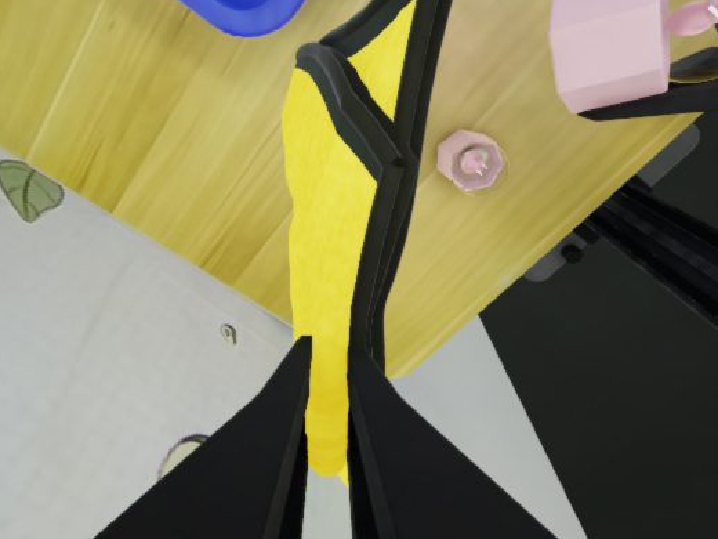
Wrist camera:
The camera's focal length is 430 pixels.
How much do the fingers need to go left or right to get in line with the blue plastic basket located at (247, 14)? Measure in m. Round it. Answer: 0.05 metres to the left
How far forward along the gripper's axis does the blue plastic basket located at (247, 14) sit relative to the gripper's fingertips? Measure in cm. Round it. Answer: ~19 centimetres
